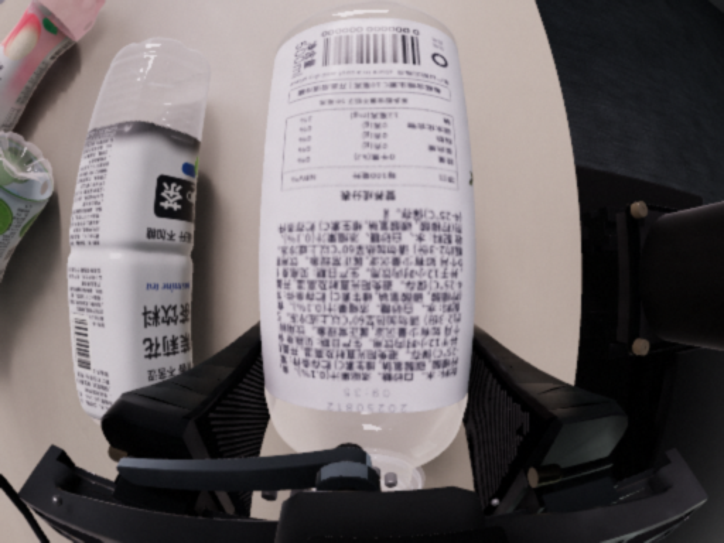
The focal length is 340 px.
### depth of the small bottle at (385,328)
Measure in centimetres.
About 7.7 centimetres from the camera.

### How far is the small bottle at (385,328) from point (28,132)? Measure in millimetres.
Around 322 millimetres, point to point.

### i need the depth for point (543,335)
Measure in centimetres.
I'd estimate 16.4 centimetres.

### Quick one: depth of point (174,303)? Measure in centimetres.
Roughly 12.5 centimetres.

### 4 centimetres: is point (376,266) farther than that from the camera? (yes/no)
Yes

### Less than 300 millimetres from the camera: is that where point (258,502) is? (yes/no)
Yes

